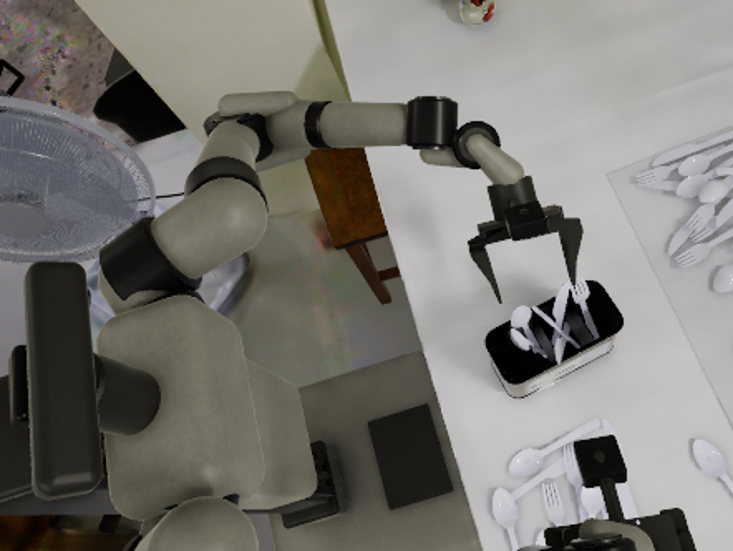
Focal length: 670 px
**the depth at the white spoon at (718, 468)?
(1) 35.9 inches
(2) 58.2 inches**
(1)

**dist pixel (47, 546) to the white spoon at (718, 468)?
(1) 77.9 inches
(2) 176.2 inches
(3) 51.8 inches
(4) 117.1 inches**
(3)

**How far does pixel (216, 120) lie from the point of view of this shot?
(1) 81.3 inches
(2) 53.6 inches
(3) 123.3 inches
(4) 35.3 inches**
(4)

**Looking at this photo, what's the depth of pixel (249, 173)?
(1) 28.8 inches
(2) 42.7 inches
(3) 19.4 inches**
(1)

**Where along the depth axis is pixel (299, 538), counting from the camera?
(1) 60.2 inches
(2) 31.2 inches
(3) 16.2 inches
(4) 116.1 inches**
(1)

